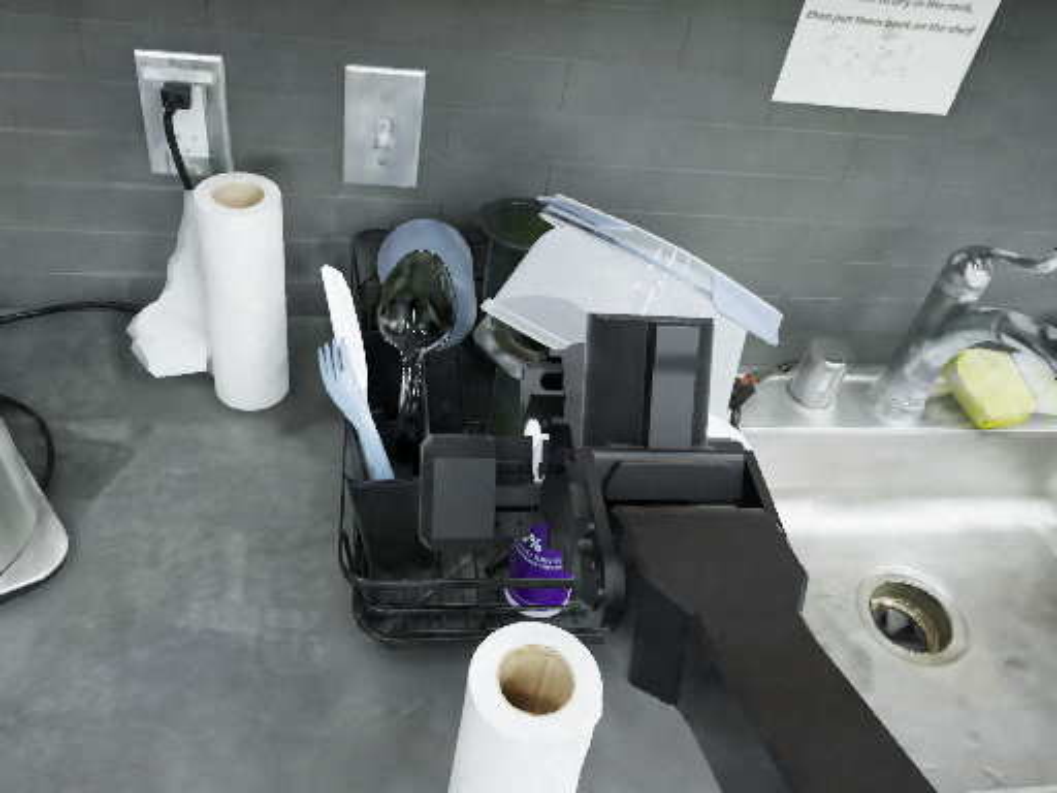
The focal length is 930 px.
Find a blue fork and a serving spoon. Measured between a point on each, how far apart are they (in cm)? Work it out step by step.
Blue fork: pixel (351, 393), depth ≈ 64.6 cm
Serving spoon: pixel (413, 312), depth ≈ 67.5 cm
Gap across the image ≈ 7.1 cm
Depth gap = 67.5 - 64.6 = 2.9 cm
Distance = √(gap across the image² + depth gap²) = √(7.1² + 2.9²) = 7.7 cm
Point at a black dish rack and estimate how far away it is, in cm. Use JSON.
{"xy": [461, 585], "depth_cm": 58.4}
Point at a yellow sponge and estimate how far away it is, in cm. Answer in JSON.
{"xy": [969, 381], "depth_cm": 98.0}
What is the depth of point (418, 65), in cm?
77.9
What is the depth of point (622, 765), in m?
0.640
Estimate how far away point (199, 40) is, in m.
0.741
